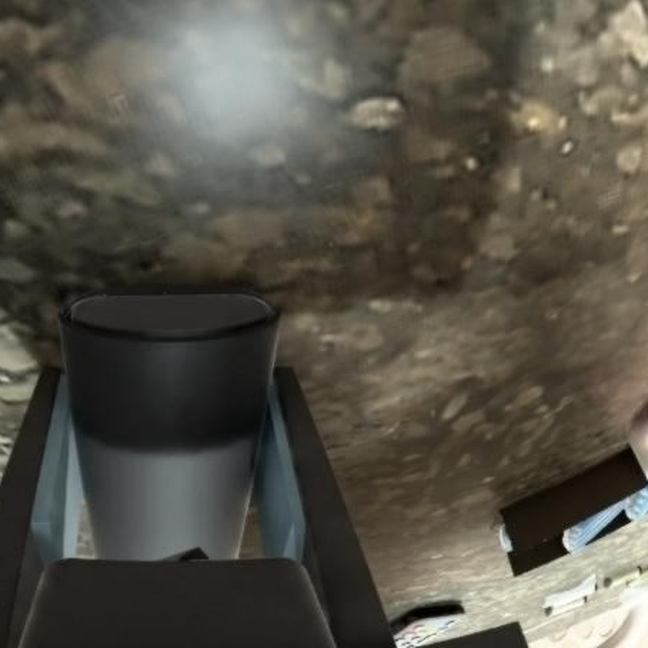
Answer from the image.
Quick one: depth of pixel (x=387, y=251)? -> About 12.2cm
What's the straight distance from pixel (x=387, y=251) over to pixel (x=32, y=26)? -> About 8.3cm
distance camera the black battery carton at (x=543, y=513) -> About 23.4cm
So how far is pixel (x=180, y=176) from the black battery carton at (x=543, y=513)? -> About 21.6cm
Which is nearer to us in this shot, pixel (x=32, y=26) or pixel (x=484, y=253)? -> Pixel (x=32, y=26)
